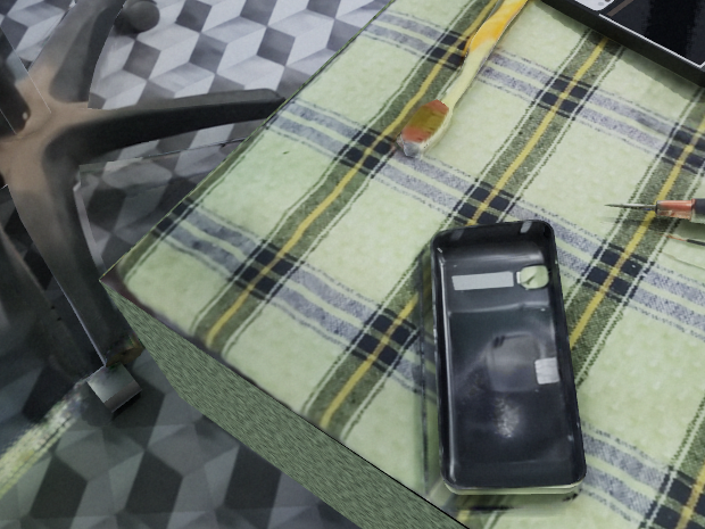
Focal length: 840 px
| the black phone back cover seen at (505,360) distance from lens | 34.6 centimeters. |
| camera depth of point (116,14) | 126.5 centimeters. |
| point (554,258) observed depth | 36.1 centimeters. |
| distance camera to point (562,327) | 34.2 centimeters. |
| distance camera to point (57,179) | 103.3 centimeters. |
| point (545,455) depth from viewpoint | 31.7 centimeters. |
